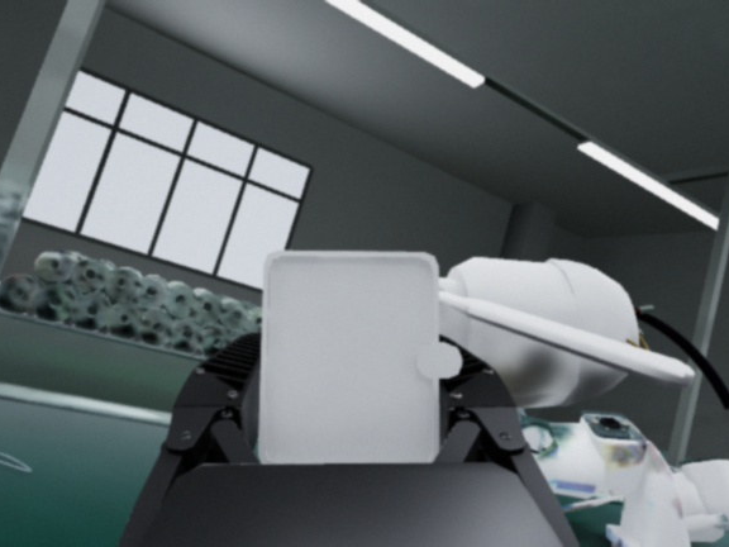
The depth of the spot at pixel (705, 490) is 61.8cm.
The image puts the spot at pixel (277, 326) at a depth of 15.7cm.
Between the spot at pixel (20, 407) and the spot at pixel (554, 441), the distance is 57.5cm.
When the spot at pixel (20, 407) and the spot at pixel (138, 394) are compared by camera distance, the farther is the spot at pixel (138, 394).
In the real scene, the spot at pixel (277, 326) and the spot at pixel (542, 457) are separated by 48.7cm, point to point.
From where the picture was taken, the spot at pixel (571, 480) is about 53.0cm away.
